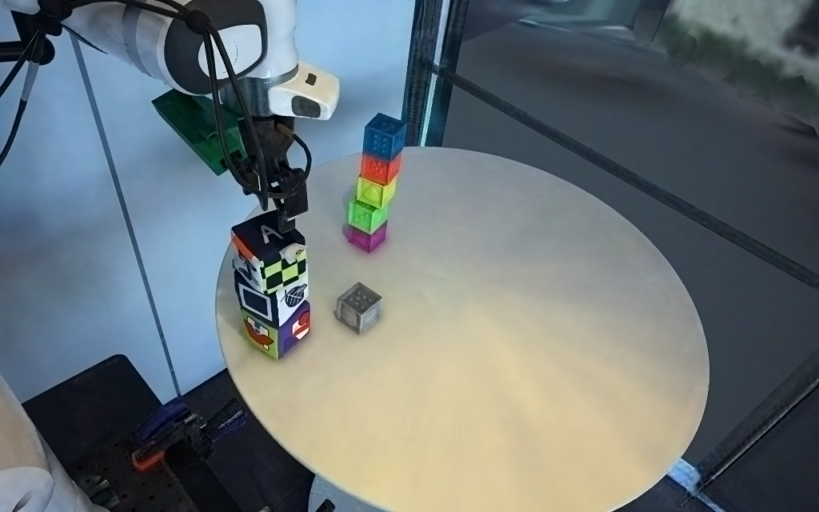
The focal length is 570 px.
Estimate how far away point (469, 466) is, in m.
0.831
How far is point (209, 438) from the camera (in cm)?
89.0
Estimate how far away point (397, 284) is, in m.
1.071
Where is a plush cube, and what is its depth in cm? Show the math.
Pixel: (281, 254)
Endpoints: (253, 217), (285, 285)
Apparent size = sqrt((285 - 253)**2 + (285 - 217)**2) = 75 px
Physical size ~ 10.5 cm
Depth = focal length * physical size / apparent size = 570 * 10.5 / 75 = 79.8 cm
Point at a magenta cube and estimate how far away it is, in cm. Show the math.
Pixel: (369, 246)
Endpoints: (348, 240), (385, 235)
Apparent size = sqrt((385 - 348)**2 + (240 - 235)**2) = 37 px
Physical size ~ 7.5 cm
Depth = focal length * physical size / apparent size = 570 * 7.5 / 37 = 115.5 cm
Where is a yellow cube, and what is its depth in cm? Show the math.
Pixel: (373, 197)
Endpoints: (356, 192), (394, 192)
Apparent size = 394 - 356 = 38 px
Physical size ~ 7.4 cm
Depth = focal length * physical size / apparent size = 570 * 7.4 / 38 = 111.0 cm
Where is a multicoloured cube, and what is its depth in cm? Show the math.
Pixel: (281, 342)
Endpoints: (244, 335), (309, 327)
Apparent size = sqrt((309 - 244)**2 + (335 - 327)**2) = 65 px
Physical size ~ 10.5 cm
Depth = focal length * physical size / apparent size = 570 * 10.5 / 65 = 92.1 cm
